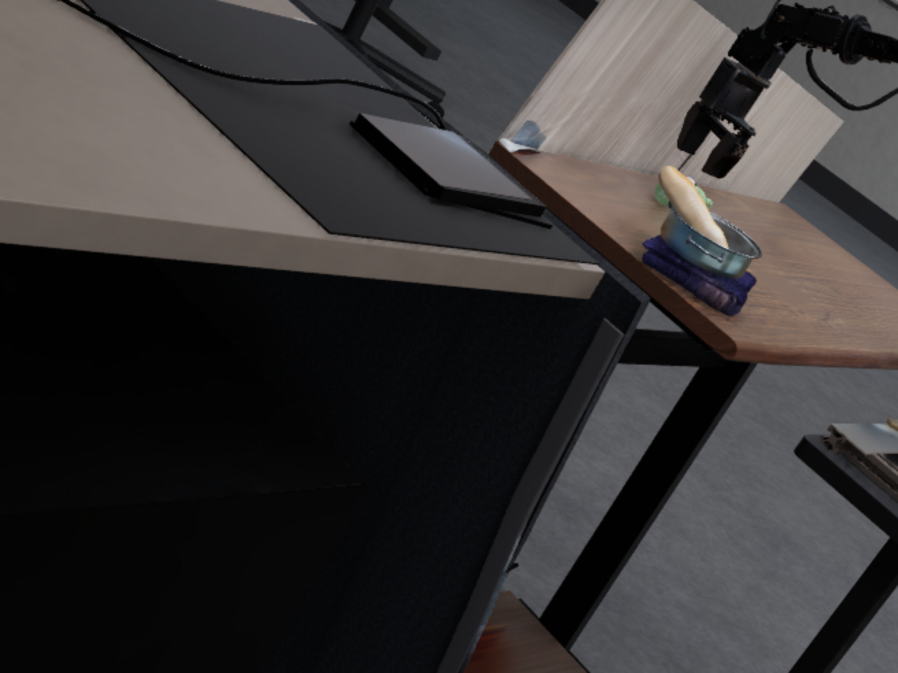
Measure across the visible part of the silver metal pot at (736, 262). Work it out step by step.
Physical span ≈ 8.9 cm
Edge pixels: (665, 219), (751, 262)
Apparent span = √((751 - 665)² + (262 - 219)²) = 96 px
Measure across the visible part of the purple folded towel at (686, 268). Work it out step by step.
Physical span ≈ 10.7 cm
Edge pixels: (643, 246), (746, 298)
Apparent span = √((746 - 643)² + (298 - 246)²) = 115 px
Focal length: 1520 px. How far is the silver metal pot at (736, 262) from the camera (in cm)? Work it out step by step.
Depth = focal length × physical span / apparent span = 1520 × 8.9 / 96 = 140.9 cm
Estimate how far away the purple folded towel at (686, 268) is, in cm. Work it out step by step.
Depth = focal length × physical span / apparent span = 1520 × 10.7 / 115 = 141.4 cm
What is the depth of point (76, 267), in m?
1.397
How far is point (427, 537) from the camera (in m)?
1.458
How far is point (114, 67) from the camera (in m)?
1.089
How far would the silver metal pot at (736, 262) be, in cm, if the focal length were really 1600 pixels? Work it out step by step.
Depth = focal length × physical span / apparent span = 1600 × 8.9 / 96 = 148.3 cm
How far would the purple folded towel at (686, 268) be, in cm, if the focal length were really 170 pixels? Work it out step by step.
Depth = focal length × physical span / apparent span = 170 × 10.7 / 115 = 15.8 cm
